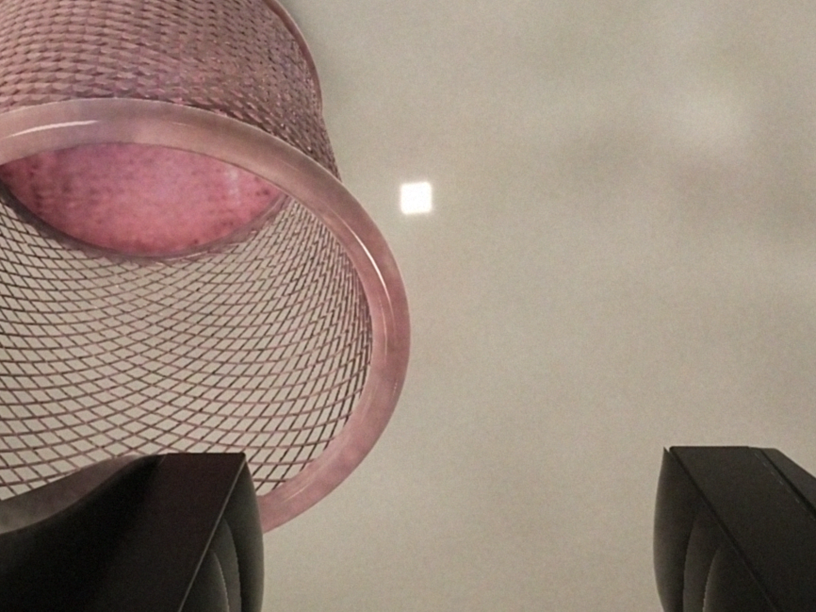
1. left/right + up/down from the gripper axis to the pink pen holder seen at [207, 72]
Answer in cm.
Left by 3.9 centimeters, up by 5.3 centimeters.
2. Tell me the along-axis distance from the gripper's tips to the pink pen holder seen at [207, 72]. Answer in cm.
About 5.9 centimeters.
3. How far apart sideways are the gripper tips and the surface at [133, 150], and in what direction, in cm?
Left by 7.0 centimeters.
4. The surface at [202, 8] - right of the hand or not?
Nope.
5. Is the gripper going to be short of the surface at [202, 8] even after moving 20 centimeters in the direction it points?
Nope.
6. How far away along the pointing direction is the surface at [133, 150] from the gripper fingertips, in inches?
About 5.1 inches.
